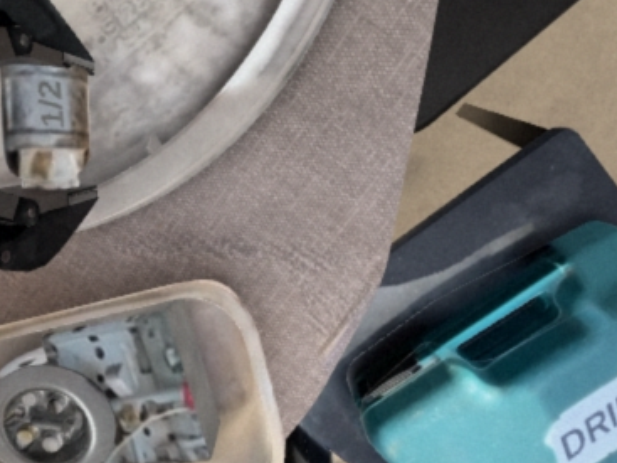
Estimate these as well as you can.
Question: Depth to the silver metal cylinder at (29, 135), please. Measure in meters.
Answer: 0.119

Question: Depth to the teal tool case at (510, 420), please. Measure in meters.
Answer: 0.432

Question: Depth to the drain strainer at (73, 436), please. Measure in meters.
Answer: 0.202

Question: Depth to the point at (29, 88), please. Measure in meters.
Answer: 0.116

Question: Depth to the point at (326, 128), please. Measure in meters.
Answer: 0.201

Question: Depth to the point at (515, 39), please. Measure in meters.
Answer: 0.664

